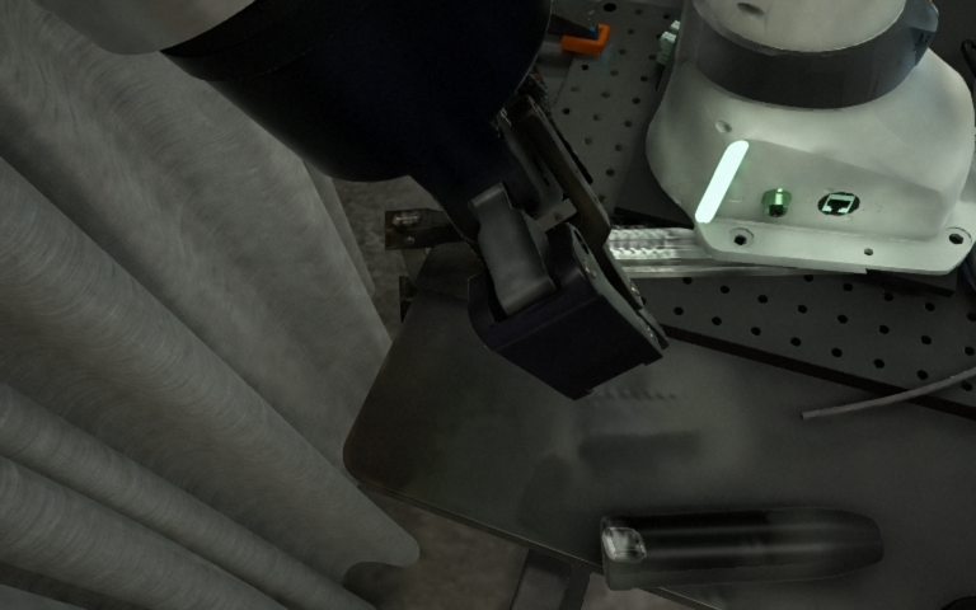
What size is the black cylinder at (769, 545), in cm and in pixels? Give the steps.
True span ≈ 15.3 cm
Edge pixels: (602, 553), (883, 541)
Span in the image = √((883 - 602)² + (553 - 541)²) = 281 px
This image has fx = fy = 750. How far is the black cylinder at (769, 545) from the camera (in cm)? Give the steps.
Distance = focal length · true span / span in the image = 750 · 15.3 / 281 = 40.8 cm
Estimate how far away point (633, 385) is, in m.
0.50
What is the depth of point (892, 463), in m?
0.46
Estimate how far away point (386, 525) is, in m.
1.01
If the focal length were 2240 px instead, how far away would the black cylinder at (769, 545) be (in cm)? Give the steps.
Distance = focal length · true span / span in the image = 2240 · 15.3 / 281 = 122.0 cm
